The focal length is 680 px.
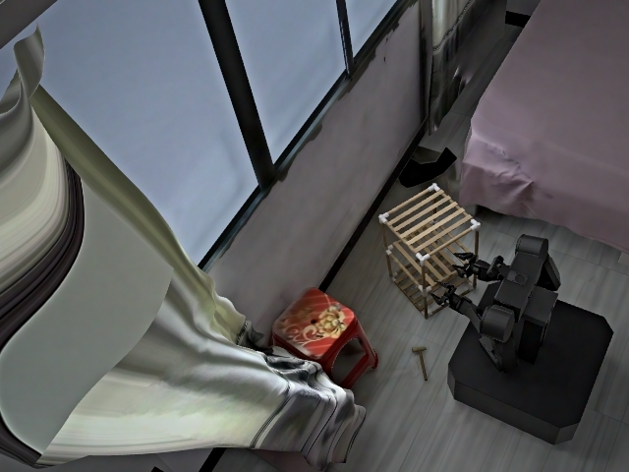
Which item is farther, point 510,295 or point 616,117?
point 616,117

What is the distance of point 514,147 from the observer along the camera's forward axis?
346.4cm

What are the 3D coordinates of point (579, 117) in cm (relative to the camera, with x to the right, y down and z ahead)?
(135.0, -60.3, 347.2)

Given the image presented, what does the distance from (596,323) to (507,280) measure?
0.691 meters

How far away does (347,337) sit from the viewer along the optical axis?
312.8cm

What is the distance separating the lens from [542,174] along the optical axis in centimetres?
342.5

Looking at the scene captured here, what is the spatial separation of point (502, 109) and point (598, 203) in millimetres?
689

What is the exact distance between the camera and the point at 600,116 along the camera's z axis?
345.2 centimetres

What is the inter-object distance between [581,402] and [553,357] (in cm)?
23.3

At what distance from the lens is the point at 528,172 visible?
3.457m

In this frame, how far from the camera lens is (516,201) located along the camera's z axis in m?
3.619

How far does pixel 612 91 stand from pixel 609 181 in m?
0.578

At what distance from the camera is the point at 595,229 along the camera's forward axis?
3478 mm

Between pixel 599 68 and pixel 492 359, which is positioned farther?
pixel 599 68

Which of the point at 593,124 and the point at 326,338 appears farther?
the point at 593,124

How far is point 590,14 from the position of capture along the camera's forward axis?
393.8 cm

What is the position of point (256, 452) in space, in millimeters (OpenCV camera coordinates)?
(-277, 1027, 3228)

